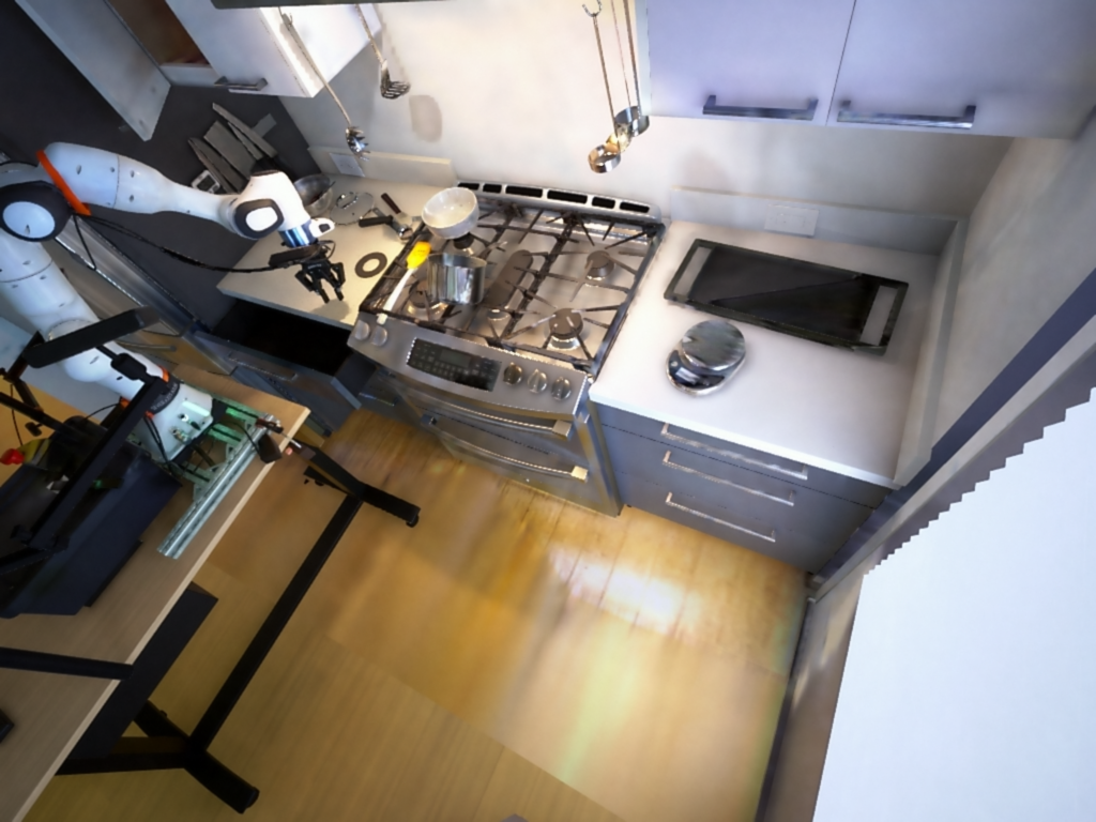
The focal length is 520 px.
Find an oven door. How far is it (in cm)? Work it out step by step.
Position in the image: (514, 460)
Opposite edges: (419, 420), (612, 492)
Apparent span = √((612 − 419)² + (492 − 420)²) = 206 px
Physical span ≈ 73.7 cm
Depth = focal length × physical span ÷ apparent span = 520 × 73.7 ÷ 206 = 186.0 cm
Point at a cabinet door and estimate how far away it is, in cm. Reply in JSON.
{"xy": [230, 34], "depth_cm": 125.8}
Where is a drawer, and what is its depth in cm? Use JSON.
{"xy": [795, 502], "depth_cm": 134.9}
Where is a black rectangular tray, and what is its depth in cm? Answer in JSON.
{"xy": [840, 316], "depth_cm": 122.0}
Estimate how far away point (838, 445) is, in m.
1.091
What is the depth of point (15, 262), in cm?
103.8
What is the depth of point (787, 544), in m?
1.617
